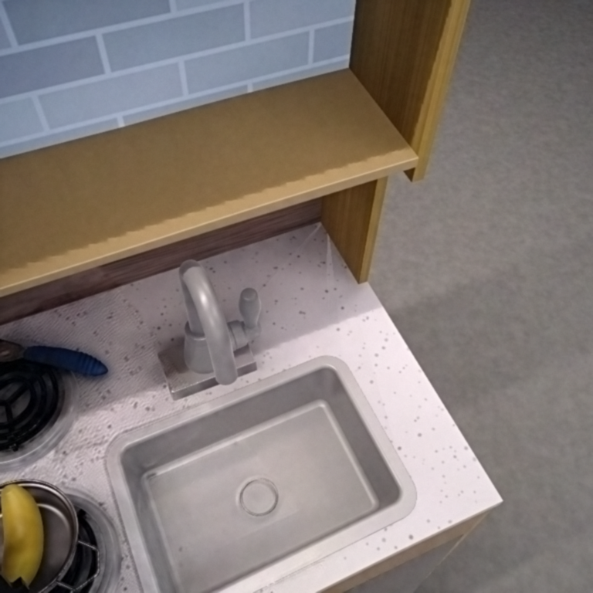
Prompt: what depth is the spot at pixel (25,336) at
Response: Measured from the camera, the spot at pixel (25,336) is 68.7 centimetres away.

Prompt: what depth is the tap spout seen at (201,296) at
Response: Measured from the camera, the tap spout seen at (201,296) is 48.7 centimetres away.

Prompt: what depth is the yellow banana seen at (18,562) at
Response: Measured from the camera, the yellow banana seen at (18,562) is 49.4 centimetres away.

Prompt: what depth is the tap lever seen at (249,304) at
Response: Measured from the camera, the tap lever seen at (249,304) is 60.3 centimetres away.

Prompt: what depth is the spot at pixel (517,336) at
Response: Measured from the camera, the spot at pixel (517,336) is 142.6 centimetres away.

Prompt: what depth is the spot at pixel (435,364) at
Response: Measured from the camera, the spot at pixel (435,364) is 138.1 centimetres away.

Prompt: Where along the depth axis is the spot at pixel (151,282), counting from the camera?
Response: Relative to the camera, the spot at pixel (151,282) sits at a depth of 73.2 centimetres.

